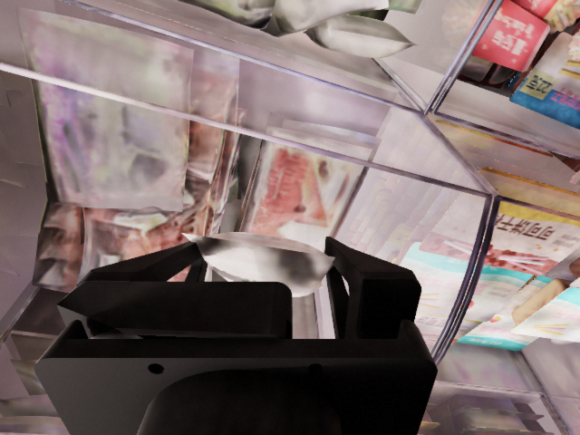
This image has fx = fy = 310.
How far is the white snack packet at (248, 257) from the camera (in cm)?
16.0
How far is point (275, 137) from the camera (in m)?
0.140
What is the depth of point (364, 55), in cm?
27.7
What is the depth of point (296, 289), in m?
0.175
